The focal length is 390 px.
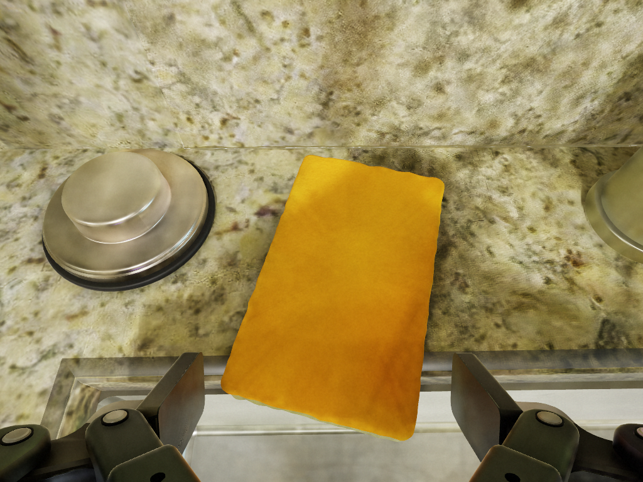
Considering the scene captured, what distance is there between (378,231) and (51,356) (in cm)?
14.5

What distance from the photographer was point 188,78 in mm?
179

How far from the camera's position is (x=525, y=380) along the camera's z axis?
16.8 centimetres

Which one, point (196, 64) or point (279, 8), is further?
point (196, 64)

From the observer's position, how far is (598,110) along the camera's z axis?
0.20 meters

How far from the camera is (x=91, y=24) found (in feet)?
0.52

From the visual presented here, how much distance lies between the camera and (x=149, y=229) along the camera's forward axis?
174mm

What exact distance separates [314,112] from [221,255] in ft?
0.28

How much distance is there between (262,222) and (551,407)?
138mm

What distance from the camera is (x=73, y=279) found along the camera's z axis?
17.1cm

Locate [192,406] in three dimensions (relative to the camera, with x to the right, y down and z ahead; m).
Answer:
(-0.041, 0.052, 0.122)

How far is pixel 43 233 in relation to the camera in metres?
0.18

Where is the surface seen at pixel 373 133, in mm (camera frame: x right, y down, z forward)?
(29, -58, 211)

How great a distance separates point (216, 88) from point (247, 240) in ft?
0.24

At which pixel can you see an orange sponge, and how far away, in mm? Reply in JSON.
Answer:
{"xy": [324, 310], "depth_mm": 150}

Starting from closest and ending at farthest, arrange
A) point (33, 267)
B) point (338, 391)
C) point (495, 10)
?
point (338, 391) → point (495, 10) → point (33, 267)

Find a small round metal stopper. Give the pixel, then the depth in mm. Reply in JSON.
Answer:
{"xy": [98, 237], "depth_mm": 168}

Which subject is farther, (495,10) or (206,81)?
(206,81)

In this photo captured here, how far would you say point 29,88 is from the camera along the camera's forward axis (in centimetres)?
18.3
